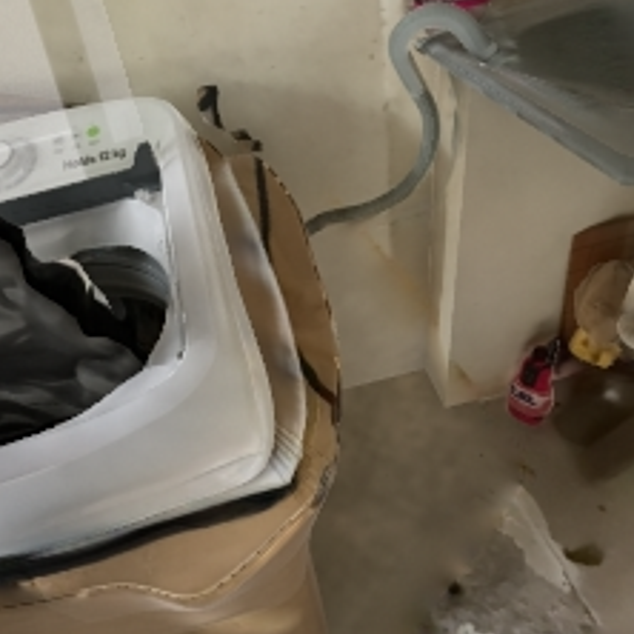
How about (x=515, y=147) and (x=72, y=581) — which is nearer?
(x=72, y=581)

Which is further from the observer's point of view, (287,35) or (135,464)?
(287,35)

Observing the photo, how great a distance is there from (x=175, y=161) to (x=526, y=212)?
719mm

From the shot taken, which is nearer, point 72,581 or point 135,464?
point 135,464

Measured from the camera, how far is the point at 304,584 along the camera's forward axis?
0.903 meters

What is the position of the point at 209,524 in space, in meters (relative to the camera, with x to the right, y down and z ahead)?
(-0.118, 0.221, 0.629)

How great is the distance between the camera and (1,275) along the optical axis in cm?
49.5

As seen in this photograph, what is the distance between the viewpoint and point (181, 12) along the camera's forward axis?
36.11 inches

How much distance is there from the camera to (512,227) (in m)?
1.228

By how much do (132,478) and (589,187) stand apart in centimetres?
102.5

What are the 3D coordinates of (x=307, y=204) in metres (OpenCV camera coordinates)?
(-0.029, -0.230, 1.229)

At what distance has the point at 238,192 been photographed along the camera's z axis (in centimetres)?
91.1

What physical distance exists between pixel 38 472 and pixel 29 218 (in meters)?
0.415

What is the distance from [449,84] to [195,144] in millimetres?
480

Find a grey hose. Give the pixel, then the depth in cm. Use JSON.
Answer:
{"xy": [424, 164], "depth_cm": 96.9}

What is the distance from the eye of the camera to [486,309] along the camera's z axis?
1.386 m

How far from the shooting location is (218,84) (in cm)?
101.0

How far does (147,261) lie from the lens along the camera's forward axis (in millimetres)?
912
